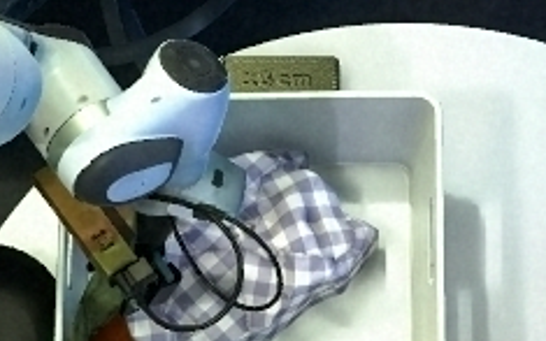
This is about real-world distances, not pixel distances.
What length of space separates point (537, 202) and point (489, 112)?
0.114m

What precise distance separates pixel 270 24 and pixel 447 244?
980 mm

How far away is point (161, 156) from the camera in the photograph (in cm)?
272.6

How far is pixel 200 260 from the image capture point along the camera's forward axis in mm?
3030

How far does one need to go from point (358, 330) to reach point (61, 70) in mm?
501

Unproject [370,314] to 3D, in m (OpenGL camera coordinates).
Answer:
(0.101, -0.149, -3.064)

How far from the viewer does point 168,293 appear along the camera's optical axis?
2.927 metres

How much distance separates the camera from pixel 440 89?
124.34 inches

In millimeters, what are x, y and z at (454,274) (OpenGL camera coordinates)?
(188, -109, -3081)

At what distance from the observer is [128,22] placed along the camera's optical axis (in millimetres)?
3822

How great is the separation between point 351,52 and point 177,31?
54.5 centimetres

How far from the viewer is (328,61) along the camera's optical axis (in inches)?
123.66

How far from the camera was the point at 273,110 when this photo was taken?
3008mm

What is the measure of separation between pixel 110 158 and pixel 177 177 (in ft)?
0.402

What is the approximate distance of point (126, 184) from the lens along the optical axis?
272.6cm

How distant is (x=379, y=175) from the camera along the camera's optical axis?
122.84 inches

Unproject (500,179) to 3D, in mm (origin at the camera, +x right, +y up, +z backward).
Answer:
(240, -10, -3119)
